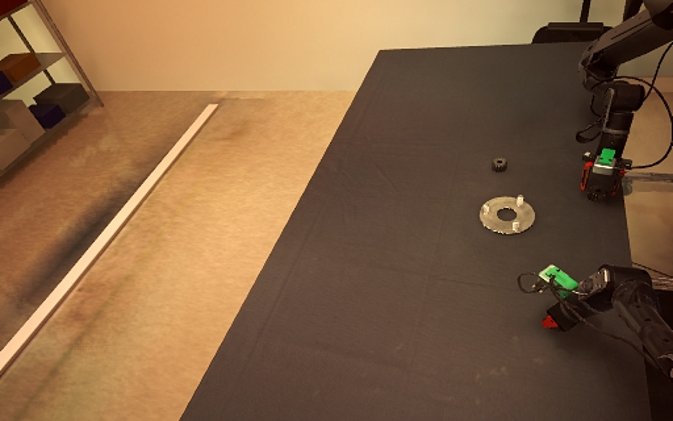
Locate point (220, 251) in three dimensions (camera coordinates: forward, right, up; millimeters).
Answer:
(2635, -666, -237)

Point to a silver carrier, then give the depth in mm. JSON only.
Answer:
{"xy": [490, 209], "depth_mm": 1240}

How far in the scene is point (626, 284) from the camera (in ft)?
2.357

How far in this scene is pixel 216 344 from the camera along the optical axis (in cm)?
218.7

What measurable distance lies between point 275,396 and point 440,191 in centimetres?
72.3

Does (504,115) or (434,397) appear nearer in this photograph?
(434,397)

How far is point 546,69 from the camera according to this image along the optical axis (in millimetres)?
1704

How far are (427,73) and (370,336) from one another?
1.199m

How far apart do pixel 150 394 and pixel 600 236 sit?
1908mm

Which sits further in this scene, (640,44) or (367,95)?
(367,95)

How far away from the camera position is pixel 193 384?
2.053 metres

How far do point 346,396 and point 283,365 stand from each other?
0.544 feet

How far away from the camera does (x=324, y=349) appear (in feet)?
3.420

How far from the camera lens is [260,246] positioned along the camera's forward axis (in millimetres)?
2603

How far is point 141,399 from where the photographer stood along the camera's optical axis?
2.052m

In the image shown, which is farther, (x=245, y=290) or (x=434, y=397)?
(x=245, y=290)

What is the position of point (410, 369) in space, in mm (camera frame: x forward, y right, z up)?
(969, 157, -334)

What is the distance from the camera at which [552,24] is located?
220.6 cm
